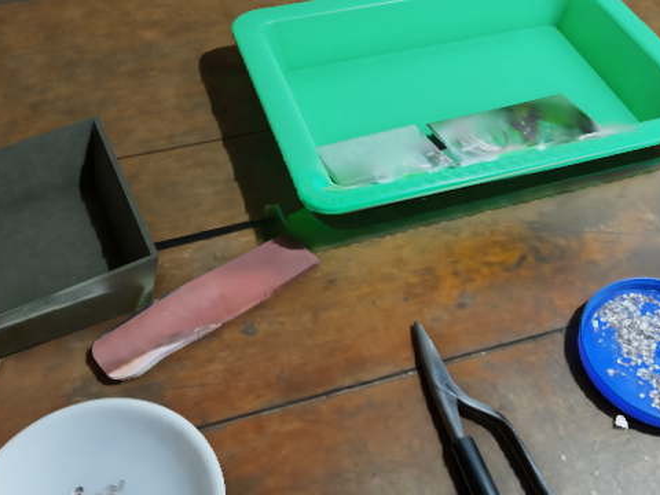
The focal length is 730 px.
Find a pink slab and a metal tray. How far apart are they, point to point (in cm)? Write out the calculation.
Pink slab: at (178, 318), depth ~ 35.9 cm
Metal tray: at (3, 286), depth ~ 37.2 cm
Offset across the image ~ 9.4 cm
Depth offset = 37.2 - 35.9 = 1.3 cm
Distance = sqrt(offset across the image**2 + depth offset**2) = sqrt(9.4**2 + 1.3**2) = 9.5 cm
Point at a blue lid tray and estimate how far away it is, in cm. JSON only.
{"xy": [596, 362], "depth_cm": 35.7}
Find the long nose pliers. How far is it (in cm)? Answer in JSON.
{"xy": [432, 365], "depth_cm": 34.8}
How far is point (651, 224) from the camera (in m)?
0.420
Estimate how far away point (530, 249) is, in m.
0.404
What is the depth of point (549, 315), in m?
0.377
